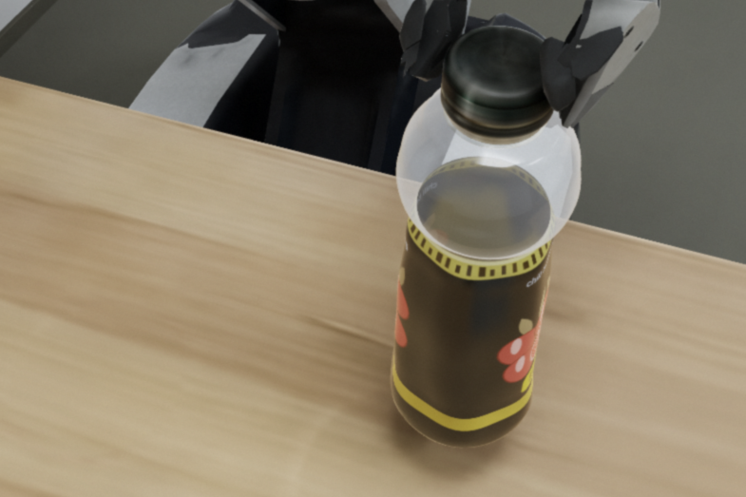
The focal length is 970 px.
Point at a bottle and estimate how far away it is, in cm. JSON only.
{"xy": [454, 329], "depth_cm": 40.8}
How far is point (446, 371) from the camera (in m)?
0.432
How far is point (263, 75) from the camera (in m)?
1.380
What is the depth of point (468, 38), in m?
0.349
